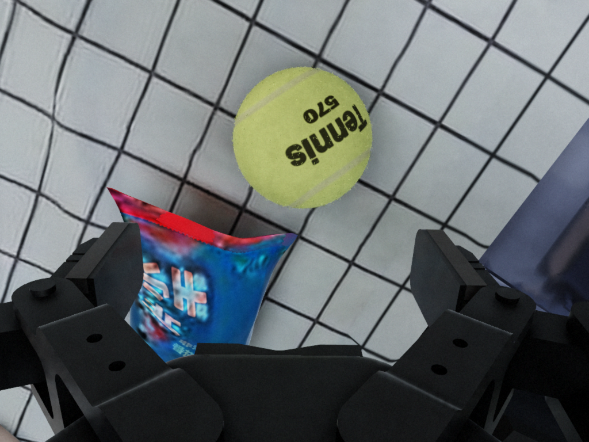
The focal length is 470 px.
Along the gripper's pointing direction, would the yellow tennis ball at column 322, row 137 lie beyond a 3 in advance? no
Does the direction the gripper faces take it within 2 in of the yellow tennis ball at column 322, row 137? yes
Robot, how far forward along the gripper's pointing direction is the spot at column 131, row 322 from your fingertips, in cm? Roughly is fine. 8 cm forward.
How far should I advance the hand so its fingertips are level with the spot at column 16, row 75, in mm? Estimated 125 mm.
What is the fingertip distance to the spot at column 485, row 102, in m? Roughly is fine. 0.17 m, roughly.
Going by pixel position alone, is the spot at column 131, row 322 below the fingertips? Yes.
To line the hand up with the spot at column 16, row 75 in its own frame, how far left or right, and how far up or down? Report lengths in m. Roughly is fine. To line the gripper up with the spot at column 16, row 75 in its own frame, it should move 0.14 m to the left and 0.04 m up.
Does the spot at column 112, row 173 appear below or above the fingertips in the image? The spot at column 112, row 173 appears above the fingertips in the image.
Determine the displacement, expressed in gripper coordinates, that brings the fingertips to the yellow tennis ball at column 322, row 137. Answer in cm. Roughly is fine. It's 2 cm to the right, 2 cm up and 6 cm forward.
